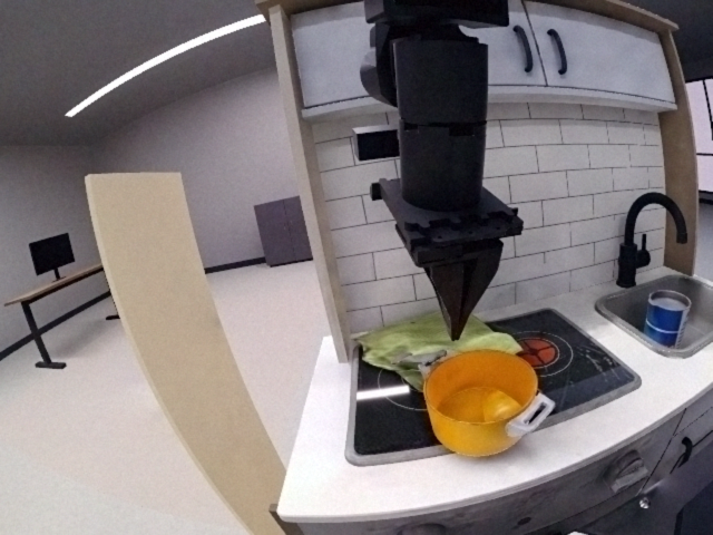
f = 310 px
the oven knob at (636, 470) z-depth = 15 centimetres.
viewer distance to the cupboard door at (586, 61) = 27 centimetres.
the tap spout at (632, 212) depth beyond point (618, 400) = 15 centimetres.
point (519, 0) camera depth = 26 centimetres.
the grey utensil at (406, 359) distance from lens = 28 centimetres.
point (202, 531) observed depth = 66 centimetres.
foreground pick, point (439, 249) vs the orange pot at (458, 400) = Point (439, 249).
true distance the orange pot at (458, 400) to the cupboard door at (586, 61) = 45 centimetres.
